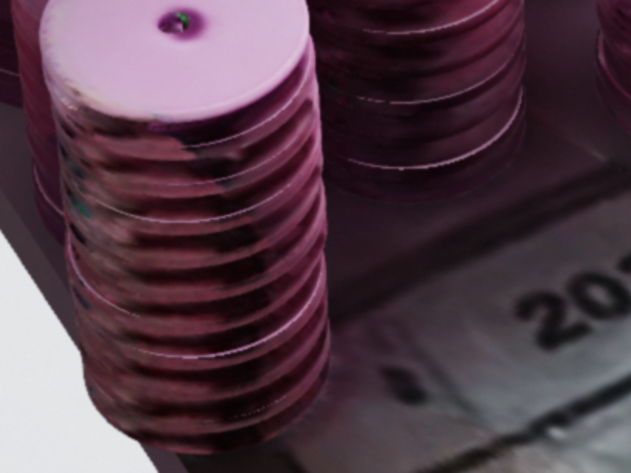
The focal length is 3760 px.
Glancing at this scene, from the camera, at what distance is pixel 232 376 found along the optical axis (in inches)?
50.23

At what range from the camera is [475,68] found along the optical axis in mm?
1356

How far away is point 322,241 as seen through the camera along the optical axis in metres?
1.276

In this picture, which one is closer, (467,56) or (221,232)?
(221,232)

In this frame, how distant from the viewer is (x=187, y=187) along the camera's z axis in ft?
3.977

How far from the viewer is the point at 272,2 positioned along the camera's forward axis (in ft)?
4.025

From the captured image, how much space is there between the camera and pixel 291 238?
1254mm

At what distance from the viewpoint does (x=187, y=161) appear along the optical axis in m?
1.212

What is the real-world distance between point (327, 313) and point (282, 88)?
0.432 feet

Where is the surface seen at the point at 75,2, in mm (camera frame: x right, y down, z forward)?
(-79, -77, 1231)

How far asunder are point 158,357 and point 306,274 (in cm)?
5.7

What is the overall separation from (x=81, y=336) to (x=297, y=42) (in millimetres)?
152

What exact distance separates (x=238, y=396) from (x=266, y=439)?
22 mm

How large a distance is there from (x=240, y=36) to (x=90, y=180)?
70 millimetres

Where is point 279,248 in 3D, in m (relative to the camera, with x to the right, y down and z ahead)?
(-0.012, 0.004, 1.251)

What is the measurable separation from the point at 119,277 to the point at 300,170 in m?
0.071

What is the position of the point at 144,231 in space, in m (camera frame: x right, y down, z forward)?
(-0.056, -0.002, 1.227)

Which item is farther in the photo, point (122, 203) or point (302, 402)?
point (302, 402)

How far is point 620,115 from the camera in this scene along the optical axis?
1408 mm

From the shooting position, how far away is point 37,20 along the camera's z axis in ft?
4.269
